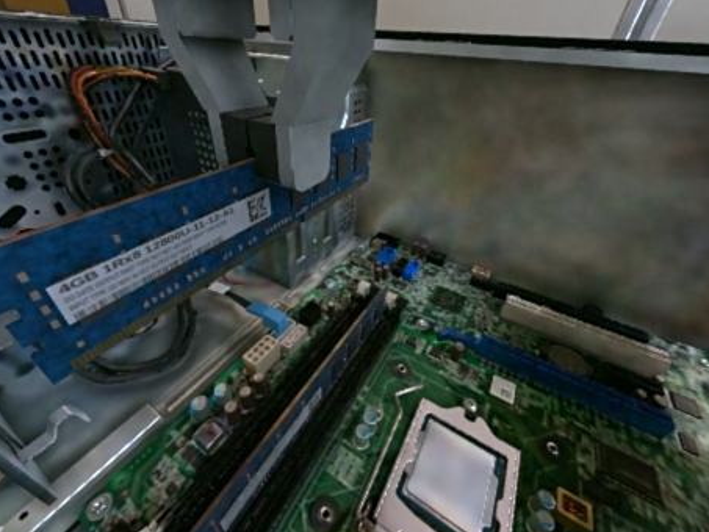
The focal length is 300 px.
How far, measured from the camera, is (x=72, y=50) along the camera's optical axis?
0.554ft

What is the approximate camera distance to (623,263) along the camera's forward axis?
0.666ft

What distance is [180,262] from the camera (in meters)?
0.073

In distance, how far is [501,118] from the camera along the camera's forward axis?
0.631 feet

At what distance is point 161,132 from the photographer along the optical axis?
0.756ft

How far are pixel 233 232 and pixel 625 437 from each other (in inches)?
7.98

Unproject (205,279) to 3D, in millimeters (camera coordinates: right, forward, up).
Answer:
(-41, 83, -3)

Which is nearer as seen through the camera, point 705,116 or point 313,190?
point 313,190

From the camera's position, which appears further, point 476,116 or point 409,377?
point 476,116

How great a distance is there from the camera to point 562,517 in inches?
4.98

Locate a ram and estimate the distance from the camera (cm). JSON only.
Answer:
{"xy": [107, 280], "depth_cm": 6.0}

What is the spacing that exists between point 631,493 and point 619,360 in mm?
75

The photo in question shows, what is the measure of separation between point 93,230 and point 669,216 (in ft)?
0.860

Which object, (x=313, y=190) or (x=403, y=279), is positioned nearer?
(x=313, y=190)

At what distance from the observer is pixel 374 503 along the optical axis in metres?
0.127

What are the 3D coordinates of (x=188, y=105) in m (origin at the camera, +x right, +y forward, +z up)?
(-0.109, 0.189, 0.107)

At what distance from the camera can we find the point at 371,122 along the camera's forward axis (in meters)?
0.135

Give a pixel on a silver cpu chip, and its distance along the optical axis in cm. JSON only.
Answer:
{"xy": [443, 467], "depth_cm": 13.4}
